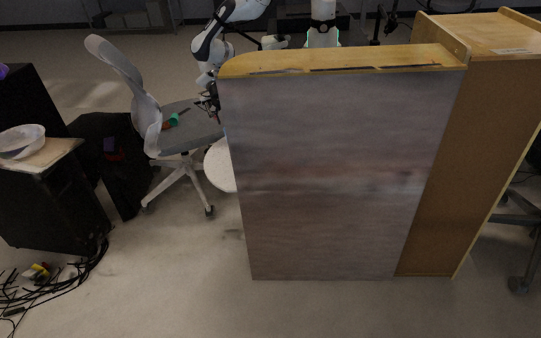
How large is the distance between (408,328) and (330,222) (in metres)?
0.544

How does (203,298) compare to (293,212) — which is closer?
(293,212)

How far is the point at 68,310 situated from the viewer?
1375 millimetres

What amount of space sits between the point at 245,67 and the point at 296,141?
0.846 feet

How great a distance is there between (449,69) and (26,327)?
5.945 feet

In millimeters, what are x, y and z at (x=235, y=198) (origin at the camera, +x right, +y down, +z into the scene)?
(-205, 172, 1861)

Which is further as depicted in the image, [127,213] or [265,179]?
[127,213]

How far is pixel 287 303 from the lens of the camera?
1348 millimetres

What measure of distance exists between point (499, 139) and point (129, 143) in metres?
1.687

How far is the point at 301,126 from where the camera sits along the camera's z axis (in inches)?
35.90

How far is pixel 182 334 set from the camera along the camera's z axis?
4.168 ft

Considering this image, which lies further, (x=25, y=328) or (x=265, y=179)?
(x=25, y=328)

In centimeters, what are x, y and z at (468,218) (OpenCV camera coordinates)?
(71.8, 18.0, 114.7)

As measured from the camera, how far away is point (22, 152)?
1.253 m

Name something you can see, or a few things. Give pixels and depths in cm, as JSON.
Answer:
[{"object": "white bowl", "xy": [28, 136], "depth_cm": 138.9}, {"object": "chair", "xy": [205, 134], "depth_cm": 157.1}]

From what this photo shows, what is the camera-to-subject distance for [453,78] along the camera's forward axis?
2.646ft

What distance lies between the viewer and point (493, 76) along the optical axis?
80.9 centimetres

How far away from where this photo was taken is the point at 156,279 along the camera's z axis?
4.818ft
